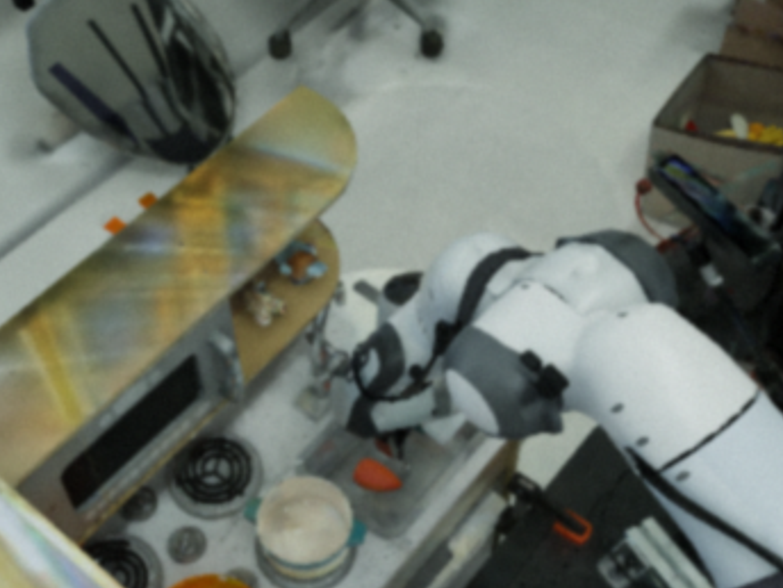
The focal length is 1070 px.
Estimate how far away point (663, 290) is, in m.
0.886
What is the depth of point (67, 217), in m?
2.634
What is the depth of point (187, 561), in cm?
141.5
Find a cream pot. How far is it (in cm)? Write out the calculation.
Location: (312, 543)
Opposite edges: (281, 480), (332, 569)
Apparent span = √((332 - 281)² + (569 - 480)²) = 103 px
Physical span ≈ 13.0 cm
Depth = focal length · physical span / apparent span = 1070 · 13.0 / 103 = 135.0 cm
